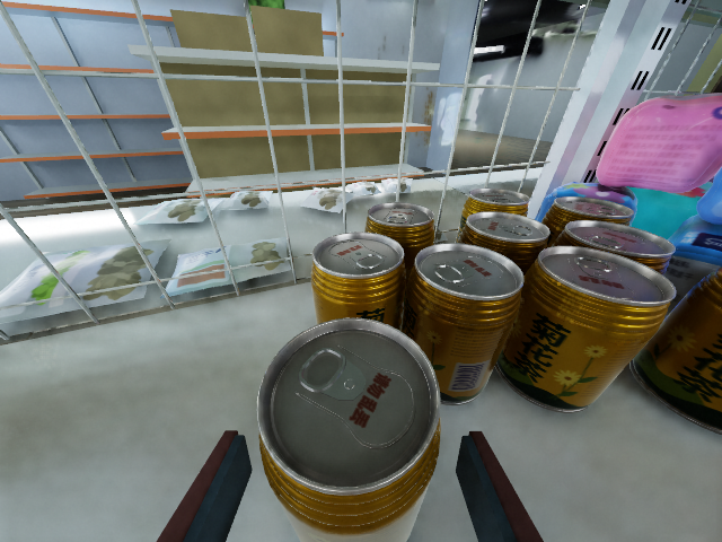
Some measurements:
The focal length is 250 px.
Is the spot at 499,378 nearer the camera than the gold can at 326,460, or is it the reverse?
=> The gold can at 326,460
What's the depth of the soft wrapped pack at 672,151 in this frame in inches?
=> 9.3 inches
What depth does the camera see the snack bag at 332,202 at in inches?
=> 16.7 inches
As seen in the photo, which lies farther from the camera: the spot at 598,527 or the spot at 548,465?
=> The spot at 548,465
Distance from the soft wrapped pack at 672,151 to the spot at 639,265 in inches?
=> 8.0 inches
Checking: how far is the spot at 623,504 from my camera right now in inches?
=> 4.8 inches
